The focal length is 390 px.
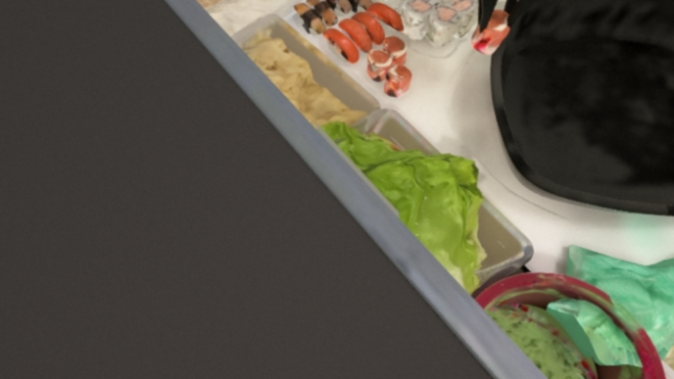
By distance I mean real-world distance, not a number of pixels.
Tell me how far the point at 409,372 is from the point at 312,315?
0.171ft

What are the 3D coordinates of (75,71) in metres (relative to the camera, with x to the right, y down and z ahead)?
(-0.184, -0.082, 0.256)

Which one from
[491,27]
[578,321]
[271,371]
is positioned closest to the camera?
[271,371]

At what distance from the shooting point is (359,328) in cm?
18.6

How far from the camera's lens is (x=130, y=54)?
26.1cm

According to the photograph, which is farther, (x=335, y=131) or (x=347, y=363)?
(x=335, y=131)

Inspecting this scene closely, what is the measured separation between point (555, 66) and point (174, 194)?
1.813 feet

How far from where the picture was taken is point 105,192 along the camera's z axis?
218 mm

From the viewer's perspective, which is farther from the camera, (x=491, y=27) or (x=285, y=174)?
(x=491, y=27)

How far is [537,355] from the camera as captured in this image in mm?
432

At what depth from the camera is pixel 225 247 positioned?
0.203 m

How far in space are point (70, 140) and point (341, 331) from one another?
8.19 inches

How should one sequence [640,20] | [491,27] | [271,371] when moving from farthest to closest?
[640,20]
[491,27]
[271,371]

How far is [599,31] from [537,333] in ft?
1.395

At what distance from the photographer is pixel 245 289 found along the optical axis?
19.4 centimetres

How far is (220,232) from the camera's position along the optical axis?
207mm

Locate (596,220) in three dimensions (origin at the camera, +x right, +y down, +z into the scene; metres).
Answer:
(0.295, 0.040, 0.487)

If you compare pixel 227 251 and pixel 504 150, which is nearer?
pixel 227 251

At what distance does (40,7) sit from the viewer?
283mm

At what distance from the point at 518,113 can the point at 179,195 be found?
18.63 inches

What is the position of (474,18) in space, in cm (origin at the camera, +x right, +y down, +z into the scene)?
(18.3, -23.2, 57.9)

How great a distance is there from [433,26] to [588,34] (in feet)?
0.697

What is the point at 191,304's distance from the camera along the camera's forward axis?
19.0 centimetres
